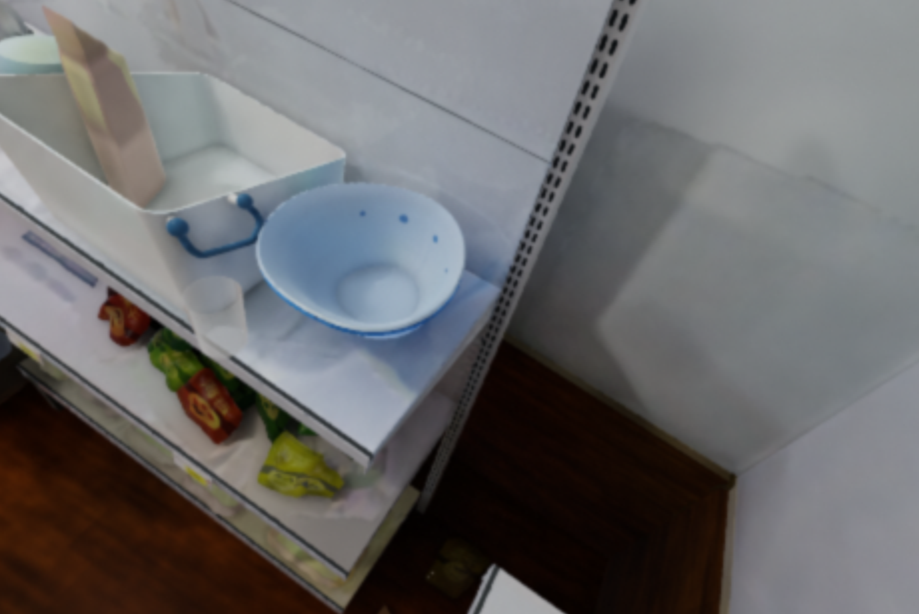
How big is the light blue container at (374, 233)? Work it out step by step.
Real size ≈ 22.8 cm
Opposite edges: (257, 258), (464, 258)
Size in the image = 464 − 257 = 207 px
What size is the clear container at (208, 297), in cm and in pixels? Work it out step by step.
Real size ≈ 9.3 cm
Opposite edges: (208, 278), (222, 357)
Size in the image = √((222 − 208)² + (357 − 278)²) = 80 px
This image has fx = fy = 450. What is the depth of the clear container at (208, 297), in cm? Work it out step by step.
Depth = focal length × real size ÷ size in the image = 450 × 9.3 ÷ 80 = 52.3 cm
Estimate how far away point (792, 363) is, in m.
0.826
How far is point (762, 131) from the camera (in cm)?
64.8
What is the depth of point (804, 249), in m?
0.710
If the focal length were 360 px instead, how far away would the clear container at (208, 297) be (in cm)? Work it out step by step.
Depth = focal length × real size ÷ size in the image = 360 × 9.3 ÷ 80 = 41.9 cm
